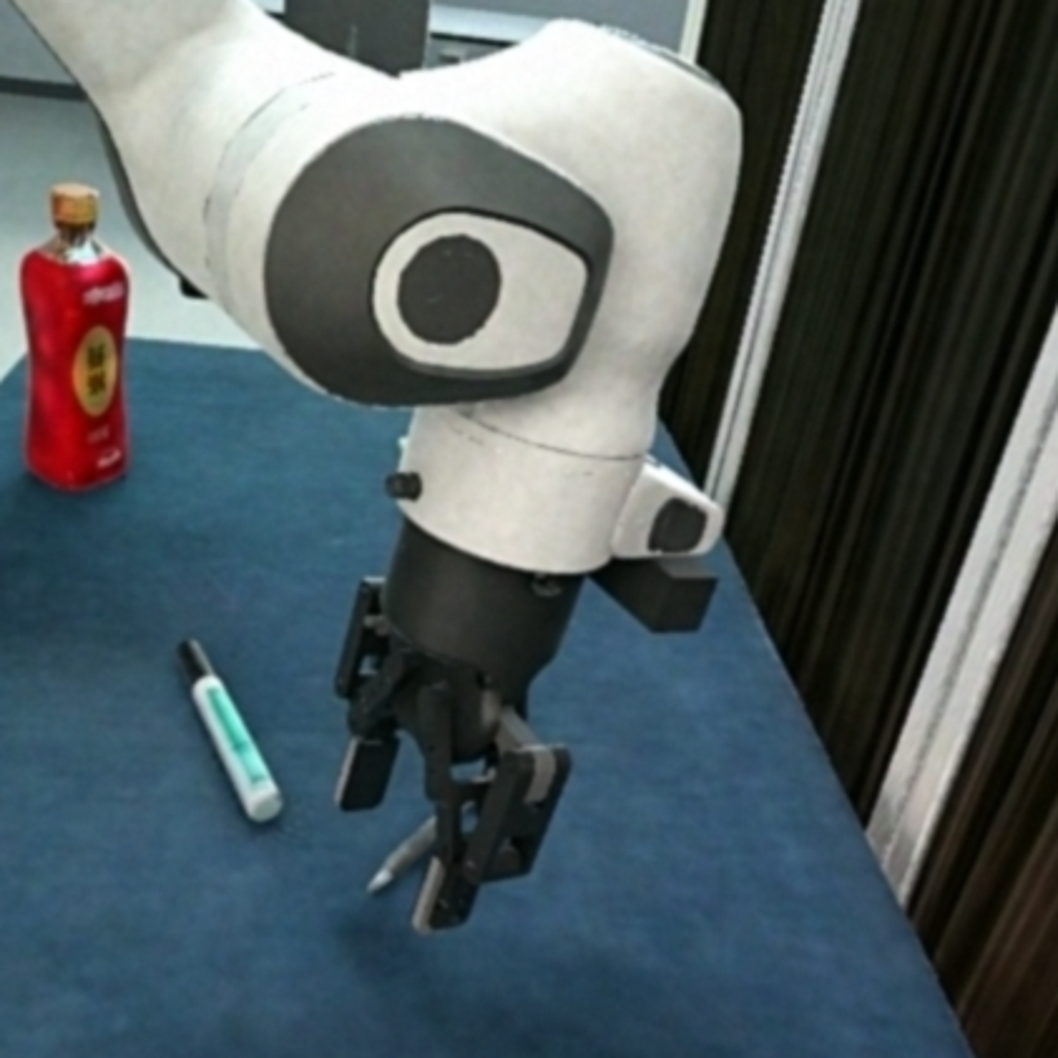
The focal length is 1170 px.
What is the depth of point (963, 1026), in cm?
87.1
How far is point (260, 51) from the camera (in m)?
0.390
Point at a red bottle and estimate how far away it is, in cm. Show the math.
Pixel: (74, 378)
Edges: (75, 234), (75, 490)
Size in the image = 490 − 234 = 256 px
True size ≈ 18.7 cm
Depth = focal length × true size ÷ size in the image = 1170 × 18.7 ÷ 256 = 85.5 cm
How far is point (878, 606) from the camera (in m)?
1.008
